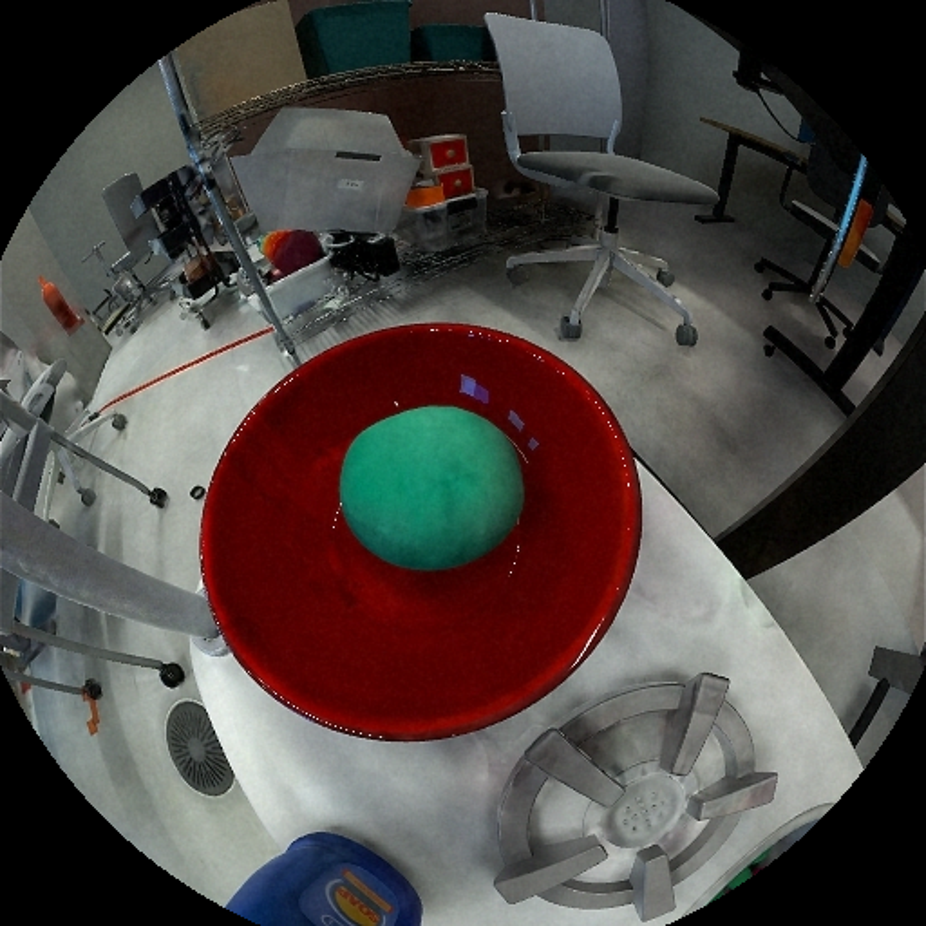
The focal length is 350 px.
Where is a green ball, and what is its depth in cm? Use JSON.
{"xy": [444, 519], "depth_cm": 10.1}
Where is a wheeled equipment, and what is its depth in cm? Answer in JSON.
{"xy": [194, 284], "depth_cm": 108.2}
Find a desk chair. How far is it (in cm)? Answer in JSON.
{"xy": [556, 96], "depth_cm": 59.7}
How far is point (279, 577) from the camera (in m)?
0.123
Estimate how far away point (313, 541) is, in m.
0.146
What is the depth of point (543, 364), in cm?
13.2
